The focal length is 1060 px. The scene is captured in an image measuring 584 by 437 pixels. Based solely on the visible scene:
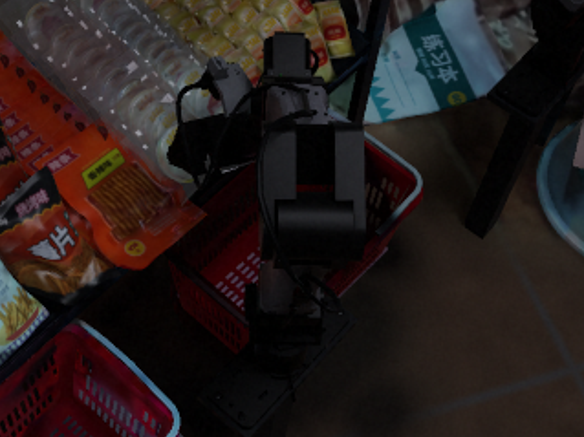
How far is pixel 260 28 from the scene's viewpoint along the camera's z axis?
152.2cm

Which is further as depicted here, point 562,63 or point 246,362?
point 562,63

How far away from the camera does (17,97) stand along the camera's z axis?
145.9cm

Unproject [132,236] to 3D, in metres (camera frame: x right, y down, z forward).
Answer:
(-0.208, 0.024, 1.378)

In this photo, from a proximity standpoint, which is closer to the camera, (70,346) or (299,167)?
(299,167)

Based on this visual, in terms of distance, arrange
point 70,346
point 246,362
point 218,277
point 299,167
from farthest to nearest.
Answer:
point 218,277, point 70,346, point 246,362, point 299,167

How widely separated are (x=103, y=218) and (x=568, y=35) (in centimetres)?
68.8

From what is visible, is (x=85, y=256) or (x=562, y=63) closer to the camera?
(x=85, y=256)

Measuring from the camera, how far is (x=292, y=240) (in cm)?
94.4

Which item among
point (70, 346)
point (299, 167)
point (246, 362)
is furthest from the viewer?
point (70, 346)

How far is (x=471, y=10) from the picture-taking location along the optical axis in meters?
2.215

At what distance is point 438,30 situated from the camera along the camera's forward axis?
2.184 metres

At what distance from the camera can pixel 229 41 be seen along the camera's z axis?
151.7 cm

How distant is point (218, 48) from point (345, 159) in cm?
59.2

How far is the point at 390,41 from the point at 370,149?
22.39 inches

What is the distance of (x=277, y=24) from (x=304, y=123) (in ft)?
1.926

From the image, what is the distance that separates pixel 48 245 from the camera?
1.275 m

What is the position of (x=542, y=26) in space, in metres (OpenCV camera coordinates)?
(0.340, -0.263, 1.484)

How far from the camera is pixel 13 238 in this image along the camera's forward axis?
1.262 metres

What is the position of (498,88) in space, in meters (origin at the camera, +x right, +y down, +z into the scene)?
(0.292, -0.186, 1.544)

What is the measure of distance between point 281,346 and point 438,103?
986mm

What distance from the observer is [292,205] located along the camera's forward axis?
0.947 meters

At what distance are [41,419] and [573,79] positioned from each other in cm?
92.2
